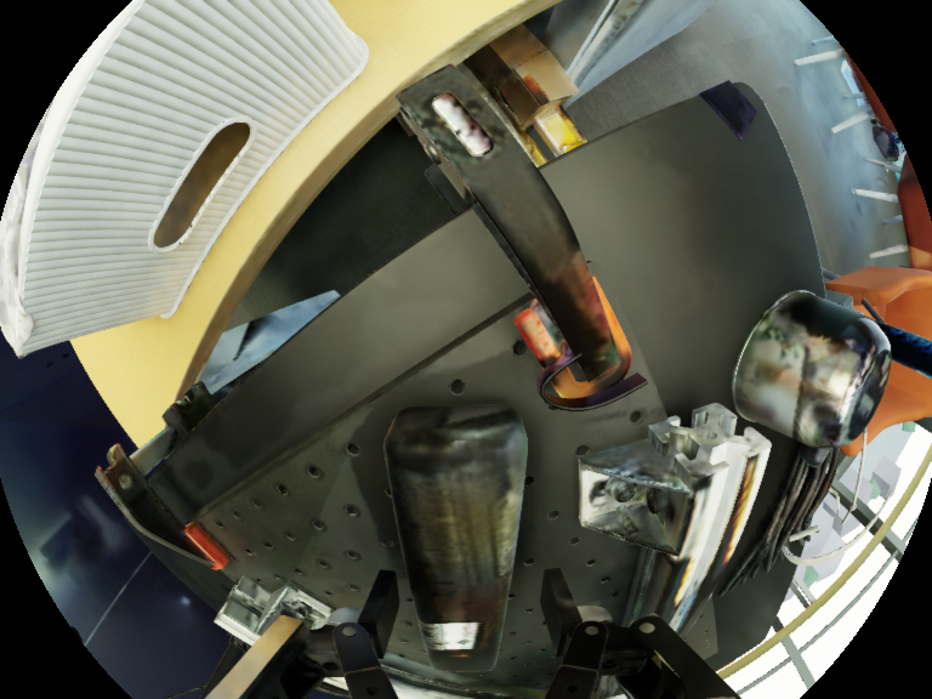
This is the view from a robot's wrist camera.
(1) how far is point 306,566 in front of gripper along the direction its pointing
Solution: Something like 23 millimeters.
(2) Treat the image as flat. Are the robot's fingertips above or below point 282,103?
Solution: In the image, the robot's fingertips are below point 282,103.
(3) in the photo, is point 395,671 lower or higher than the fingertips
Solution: In the photo, point 395,671 appears lower than the fingertips.
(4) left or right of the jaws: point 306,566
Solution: Left, I think.
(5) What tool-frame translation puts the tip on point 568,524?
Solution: It's 46 millimeters to the right, 26 millimeters up and 7 millimeters forward.
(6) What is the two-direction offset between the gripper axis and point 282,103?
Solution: About 116 millimeters to the left and 260 millimeters up.
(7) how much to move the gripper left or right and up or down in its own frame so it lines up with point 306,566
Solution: The in-plane displacement from the gripper axis to point 306,566 amounts to 94 millimeters to the left and 19 millimeters down.
